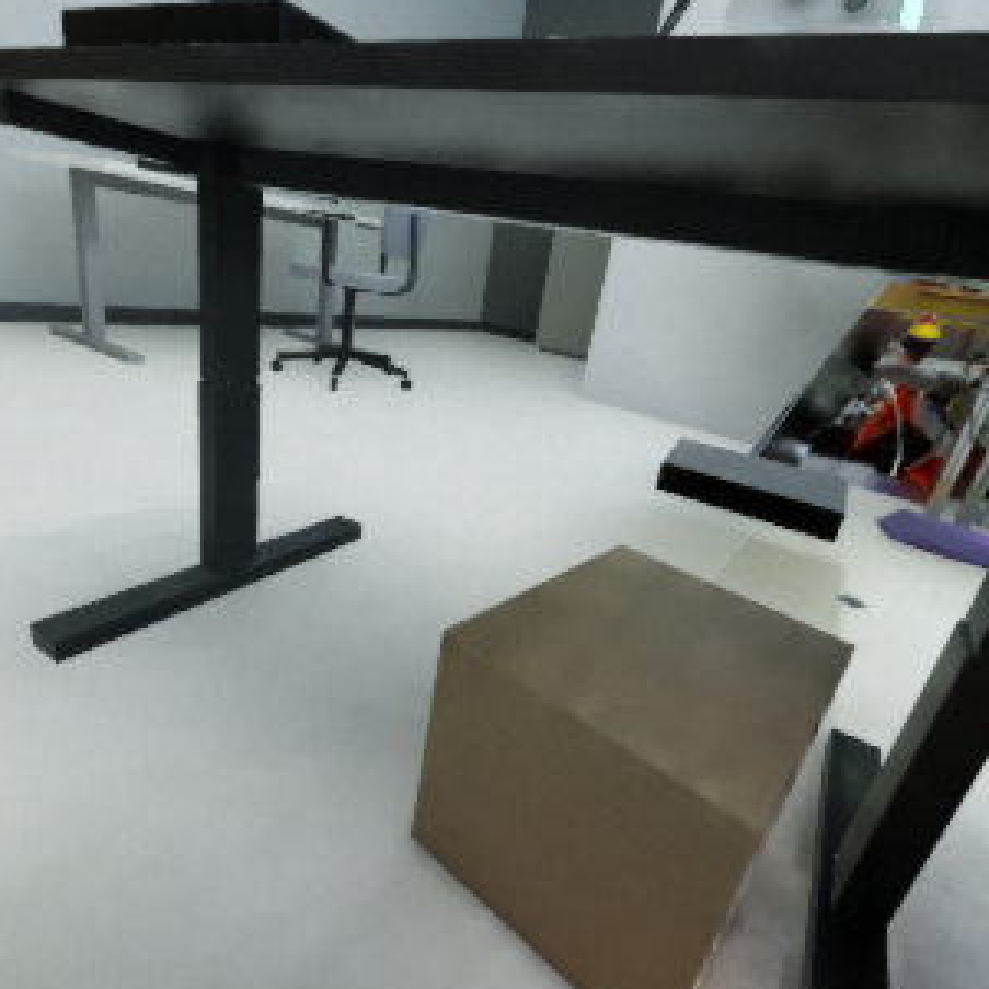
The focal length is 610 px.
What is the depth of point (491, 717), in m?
0.555
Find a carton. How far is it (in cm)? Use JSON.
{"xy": [566, 777], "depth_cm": 51.1}
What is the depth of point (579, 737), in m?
0.494
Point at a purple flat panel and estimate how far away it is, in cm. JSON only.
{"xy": [984, 560], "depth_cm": 182.6}
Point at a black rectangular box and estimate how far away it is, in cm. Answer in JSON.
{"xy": [783, 491], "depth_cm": 191.9}
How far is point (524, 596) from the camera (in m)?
0.660
